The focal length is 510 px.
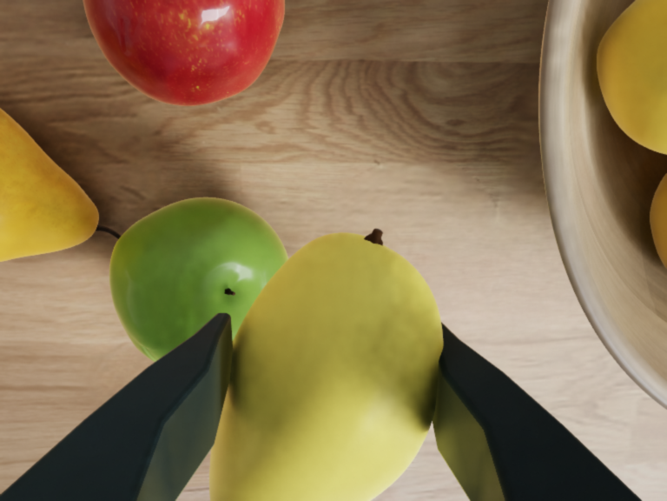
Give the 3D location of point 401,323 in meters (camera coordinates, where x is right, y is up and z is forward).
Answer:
(0.015, -0.016, 0.111)

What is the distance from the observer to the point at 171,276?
0.660ft

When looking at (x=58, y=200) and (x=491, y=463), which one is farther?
(x=58, y=200)

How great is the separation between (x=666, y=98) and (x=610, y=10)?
0.063m

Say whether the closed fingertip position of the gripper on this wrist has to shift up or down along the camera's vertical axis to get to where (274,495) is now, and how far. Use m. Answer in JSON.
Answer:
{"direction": "down", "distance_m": 0.032}

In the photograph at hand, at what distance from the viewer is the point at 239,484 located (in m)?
0.131

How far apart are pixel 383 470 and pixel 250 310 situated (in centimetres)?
5.4

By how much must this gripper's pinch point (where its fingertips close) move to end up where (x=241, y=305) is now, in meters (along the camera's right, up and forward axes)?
(-0.038, 0.004, 0.072)

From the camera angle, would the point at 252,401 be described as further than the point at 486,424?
Yes

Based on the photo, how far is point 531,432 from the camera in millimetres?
95

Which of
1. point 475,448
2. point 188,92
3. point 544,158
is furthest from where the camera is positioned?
point 188,92

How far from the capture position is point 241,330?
0.143 metres

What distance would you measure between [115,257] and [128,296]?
0.065 ft

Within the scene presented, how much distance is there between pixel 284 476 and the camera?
0.396 ft

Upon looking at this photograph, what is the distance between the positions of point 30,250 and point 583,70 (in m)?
0.253

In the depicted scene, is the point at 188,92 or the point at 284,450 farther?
the point at 188,92

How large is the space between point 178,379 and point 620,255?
20.0cm

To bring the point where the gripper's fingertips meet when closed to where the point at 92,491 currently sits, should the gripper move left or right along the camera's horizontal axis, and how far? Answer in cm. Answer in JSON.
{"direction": "left", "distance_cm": 3.6}

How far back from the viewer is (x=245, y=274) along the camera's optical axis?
218mm

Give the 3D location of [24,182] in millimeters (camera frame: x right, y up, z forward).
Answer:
(-132, 29, 218)

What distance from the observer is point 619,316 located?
0.190 metres

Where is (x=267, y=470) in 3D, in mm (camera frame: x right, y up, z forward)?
(-16, -53, 123)

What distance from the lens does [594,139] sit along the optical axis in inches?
9.02

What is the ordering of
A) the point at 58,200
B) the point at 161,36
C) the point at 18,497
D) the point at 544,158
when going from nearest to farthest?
the point at 18,497 → the point at 544,158 → the point at 161,36 → the point at 58,200

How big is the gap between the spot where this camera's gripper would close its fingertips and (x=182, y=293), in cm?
8.0

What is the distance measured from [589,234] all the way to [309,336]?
13.7cm

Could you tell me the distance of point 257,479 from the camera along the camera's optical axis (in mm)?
126
